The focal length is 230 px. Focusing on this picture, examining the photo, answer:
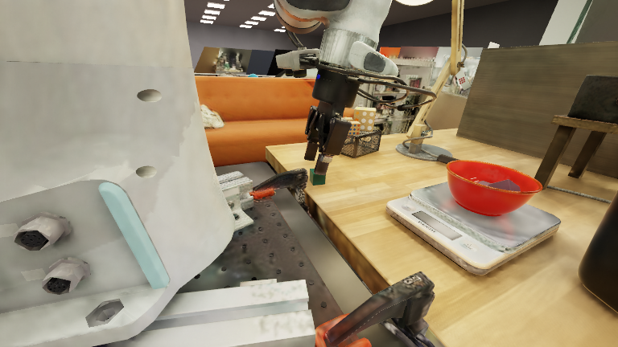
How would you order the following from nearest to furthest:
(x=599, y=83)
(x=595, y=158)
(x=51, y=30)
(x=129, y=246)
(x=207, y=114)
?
(x=51, y=30), (x=129, y=246), (x=599, y=83), (x=595, y=158), (x=207, y=114)

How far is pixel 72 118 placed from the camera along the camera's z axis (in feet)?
0.366

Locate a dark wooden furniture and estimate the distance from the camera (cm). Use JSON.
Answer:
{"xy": [566, 132], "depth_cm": 41.5}

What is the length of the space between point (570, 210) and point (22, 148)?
2.177 ft

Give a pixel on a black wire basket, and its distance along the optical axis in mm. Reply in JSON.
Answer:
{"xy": [358, 144], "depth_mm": 579}

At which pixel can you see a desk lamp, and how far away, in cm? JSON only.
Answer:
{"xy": [456, 46], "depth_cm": 56.7}

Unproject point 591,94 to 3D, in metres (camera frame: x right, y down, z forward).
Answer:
(0.464, -0.130, 0.377)

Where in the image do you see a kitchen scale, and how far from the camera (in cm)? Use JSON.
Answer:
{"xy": [485, 244], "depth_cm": 27.9}

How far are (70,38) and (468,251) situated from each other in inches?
14.49

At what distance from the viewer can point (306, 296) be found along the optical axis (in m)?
0.161

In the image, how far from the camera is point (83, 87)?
0.110m

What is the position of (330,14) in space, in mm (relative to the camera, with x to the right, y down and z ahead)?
(30, -226, 326)

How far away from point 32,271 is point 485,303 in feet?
1.143

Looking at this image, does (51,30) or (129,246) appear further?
(129,246)

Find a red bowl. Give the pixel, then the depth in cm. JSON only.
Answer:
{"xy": [463, 196], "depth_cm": 32.1}

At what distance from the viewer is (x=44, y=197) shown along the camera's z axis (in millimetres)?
111

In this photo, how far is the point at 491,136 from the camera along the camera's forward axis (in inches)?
29.85

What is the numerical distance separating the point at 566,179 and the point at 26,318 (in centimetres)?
84.4

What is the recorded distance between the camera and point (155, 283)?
0.142 metres

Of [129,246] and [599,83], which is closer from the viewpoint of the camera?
[129,246]

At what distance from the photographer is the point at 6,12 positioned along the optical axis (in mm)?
93

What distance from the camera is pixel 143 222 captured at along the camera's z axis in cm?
12.9
